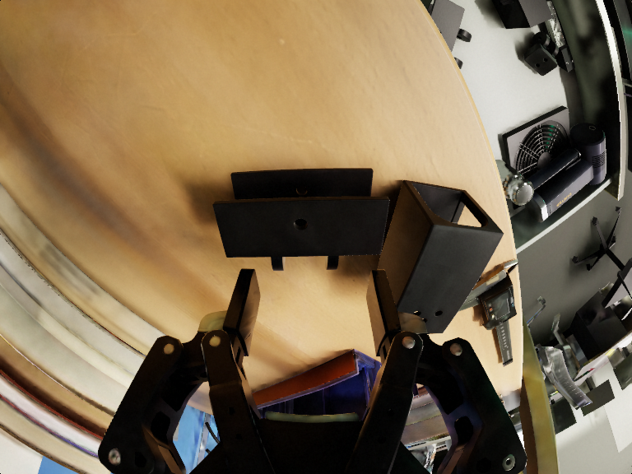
[INFO] lateral correction for the caliper: 6 inches right
[INFO] range to the point at 109,209 from gripper tips: 6 inches
[INFO] the caliper distance along gripper axis: 1 inch
[INFO] lateral correction for the point at 225,83: Left
